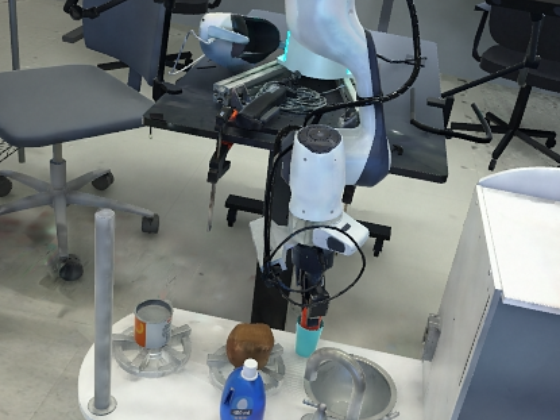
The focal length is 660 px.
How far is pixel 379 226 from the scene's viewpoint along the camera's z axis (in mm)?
2378

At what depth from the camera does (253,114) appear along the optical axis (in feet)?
4.151

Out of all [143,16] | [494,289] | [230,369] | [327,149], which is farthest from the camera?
[143,16]

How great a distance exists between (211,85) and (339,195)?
0.571 metres

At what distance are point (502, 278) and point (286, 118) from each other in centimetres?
65.3

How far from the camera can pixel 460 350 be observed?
0.919 meters

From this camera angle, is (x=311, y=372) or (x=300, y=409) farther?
(x=300, y=409)

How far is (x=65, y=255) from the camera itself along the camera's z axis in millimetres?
1998

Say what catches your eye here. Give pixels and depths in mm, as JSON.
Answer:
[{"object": "blue detergent bottle", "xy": [234, 411], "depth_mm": 1017}, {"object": "office chair", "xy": [85, 110], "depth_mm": 1962}, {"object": "brown bread loaf", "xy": [250, 346], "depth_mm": 1099}, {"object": "tap spout", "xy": [358, 388], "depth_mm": 983}, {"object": "white curved panel", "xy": [528, 180], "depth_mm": 1021}]

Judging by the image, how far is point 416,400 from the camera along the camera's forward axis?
3.766 feet

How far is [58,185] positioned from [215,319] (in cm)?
112.6

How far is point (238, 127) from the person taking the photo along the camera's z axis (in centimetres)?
129.6

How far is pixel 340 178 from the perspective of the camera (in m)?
1.015

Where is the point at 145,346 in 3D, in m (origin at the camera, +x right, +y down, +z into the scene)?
(-0.230, 0.233, 1.146)

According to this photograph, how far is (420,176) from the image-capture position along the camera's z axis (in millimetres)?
1233

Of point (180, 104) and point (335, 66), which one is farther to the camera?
point (335, 66)

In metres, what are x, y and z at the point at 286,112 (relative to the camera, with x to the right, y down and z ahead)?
(0.014, -0.201, 1.373)

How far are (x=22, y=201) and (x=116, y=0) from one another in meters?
1.017
